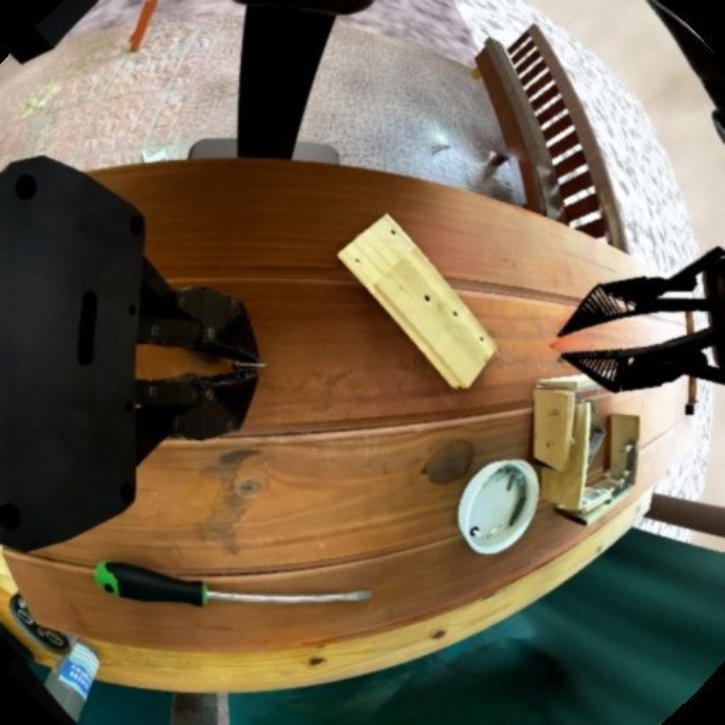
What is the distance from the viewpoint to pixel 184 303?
0.11 m

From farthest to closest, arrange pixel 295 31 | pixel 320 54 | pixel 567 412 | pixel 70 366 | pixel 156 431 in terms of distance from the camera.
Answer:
pixel 320 54, pixel 295 31, pixel 567 412, pixel 156 431, pixel 70 366

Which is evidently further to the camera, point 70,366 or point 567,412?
point 567,412

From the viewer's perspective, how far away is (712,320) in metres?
0.13

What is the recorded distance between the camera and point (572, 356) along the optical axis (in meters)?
0.20

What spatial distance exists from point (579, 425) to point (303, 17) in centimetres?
69.0

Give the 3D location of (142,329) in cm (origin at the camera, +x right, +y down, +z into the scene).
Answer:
(-7.0, -1.1, 8.6)

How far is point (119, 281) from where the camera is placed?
6.1cm

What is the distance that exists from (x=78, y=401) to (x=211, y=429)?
8.3cm

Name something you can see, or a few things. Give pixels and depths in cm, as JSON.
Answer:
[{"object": "white bowl", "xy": [476, 509], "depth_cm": 28.6}, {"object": "light wooden block", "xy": [470, 350], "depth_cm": 27.2}]

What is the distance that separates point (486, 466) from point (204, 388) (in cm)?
26.9

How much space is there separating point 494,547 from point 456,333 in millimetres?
225

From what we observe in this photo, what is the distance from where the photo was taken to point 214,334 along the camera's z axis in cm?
13.3

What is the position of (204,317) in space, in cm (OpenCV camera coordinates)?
(-6.6, -1.9, 12.4)

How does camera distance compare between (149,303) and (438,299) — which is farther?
(438,299)

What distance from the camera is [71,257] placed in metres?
0.04

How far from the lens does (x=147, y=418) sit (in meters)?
0.10

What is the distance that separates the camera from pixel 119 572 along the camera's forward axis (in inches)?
6.30
